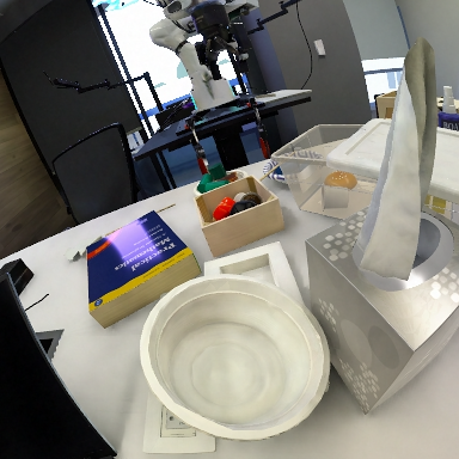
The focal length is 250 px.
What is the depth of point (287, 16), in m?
1.17
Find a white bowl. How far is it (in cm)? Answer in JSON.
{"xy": [193, 365], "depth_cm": 21.1}
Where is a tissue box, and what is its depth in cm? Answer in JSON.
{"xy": [436, 299], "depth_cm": 8.6}
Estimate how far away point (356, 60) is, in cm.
128.0
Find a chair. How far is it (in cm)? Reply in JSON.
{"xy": [93, 161], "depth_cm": 99.9}
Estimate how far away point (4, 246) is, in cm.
152.6
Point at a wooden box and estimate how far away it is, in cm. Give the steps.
Location: (231, 232)
Edges: (202, 228), (278, 197)
Size in pixels = sqrt((278 - 202)^2 + (228 - 197)^2) = 82 px
True size: about 13.0 cm
Depth = focal length * true size / size in pixels = 250 * 13.0 / 82 = 39.6 cm
